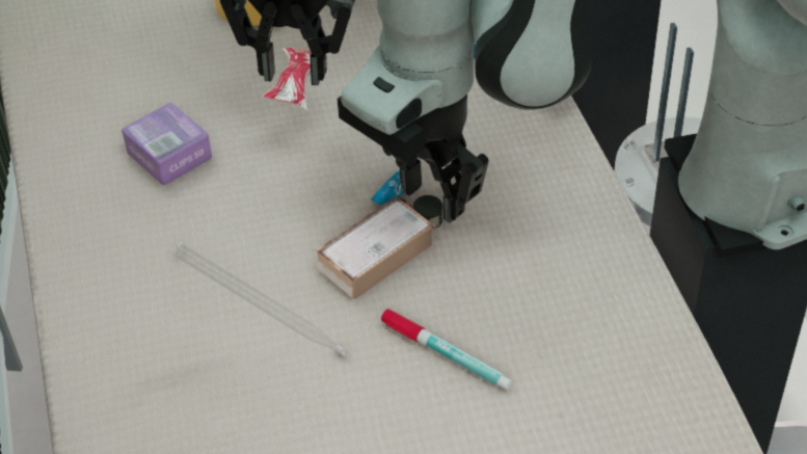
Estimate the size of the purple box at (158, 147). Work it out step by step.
Physical span ~ 7.7 cm
Edge pixels: (136, 160), (198, 125)
Span in pixels = sqrt((198 - 136)**2 + (160 - 125)**2) = 71 px
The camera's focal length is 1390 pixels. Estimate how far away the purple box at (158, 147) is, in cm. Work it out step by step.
Distance = focal length * physical span / span in pixels = 1390 * 7.7 / 71 = 150.7 cm
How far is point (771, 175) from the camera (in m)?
1.395
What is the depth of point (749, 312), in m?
1.550
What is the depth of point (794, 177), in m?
1.410
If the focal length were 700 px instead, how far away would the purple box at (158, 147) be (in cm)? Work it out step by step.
Distance = focal length * physical span / span in pixels = 700 * 7.7 / 71 = 75.9 cm
